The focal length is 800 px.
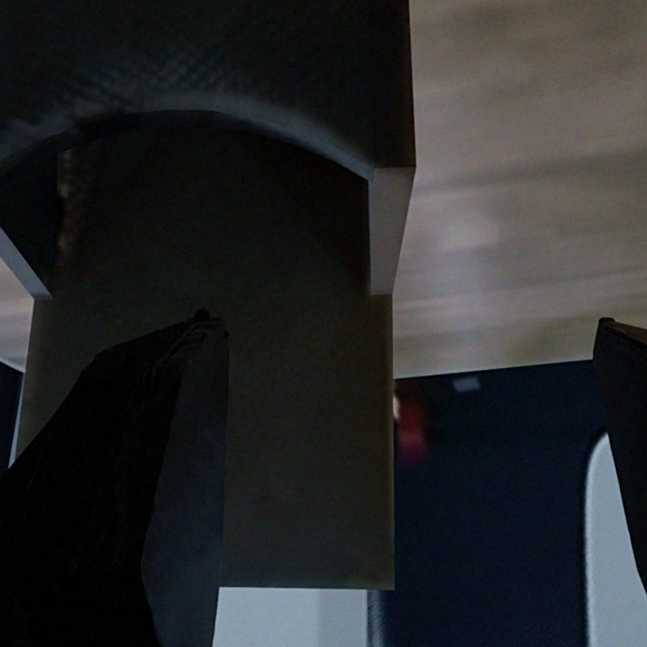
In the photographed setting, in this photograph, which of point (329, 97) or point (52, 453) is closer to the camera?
point (52, 453)

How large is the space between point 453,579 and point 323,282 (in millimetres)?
1156

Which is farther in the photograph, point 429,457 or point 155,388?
point 429,457

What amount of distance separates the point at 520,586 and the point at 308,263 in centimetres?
115.7

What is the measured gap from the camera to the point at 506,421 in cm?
130.8

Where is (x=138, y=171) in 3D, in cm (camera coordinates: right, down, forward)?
(-4.2, -3.5, 18.2)

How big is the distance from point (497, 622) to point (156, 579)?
1.250 meters

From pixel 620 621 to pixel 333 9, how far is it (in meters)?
1.196

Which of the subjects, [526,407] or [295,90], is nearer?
[295,90]

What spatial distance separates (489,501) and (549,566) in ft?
0.428

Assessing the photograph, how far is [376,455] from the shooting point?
16.5cm

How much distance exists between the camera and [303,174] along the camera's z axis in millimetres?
179

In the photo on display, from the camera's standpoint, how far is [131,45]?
14.0cm

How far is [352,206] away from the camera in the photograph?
0.579 feet

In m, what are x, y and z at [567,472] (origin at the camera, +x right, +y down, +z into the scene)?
(0.379, 0.233, 1.243)

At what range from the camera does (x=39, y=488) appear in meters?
0.064

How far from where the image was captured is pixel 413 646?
1.213 m

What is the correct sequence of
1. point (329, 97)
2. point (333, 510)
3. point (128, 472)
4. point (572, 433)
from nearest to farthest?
point (128, 472)
point (329, 97)
point (333, 510)
point (572, 433)

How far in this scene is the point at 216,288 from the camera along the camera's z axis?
17.5 cm

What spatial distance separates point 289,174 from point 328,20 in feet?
0.158

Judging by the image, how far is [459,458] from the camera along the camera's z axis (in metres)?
1.305

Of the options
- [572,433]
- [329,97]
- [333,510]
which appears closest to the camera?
[329,97]

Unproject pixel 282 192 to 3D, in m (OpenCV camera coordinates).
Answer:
(-0.009, -0.029, 0.179)
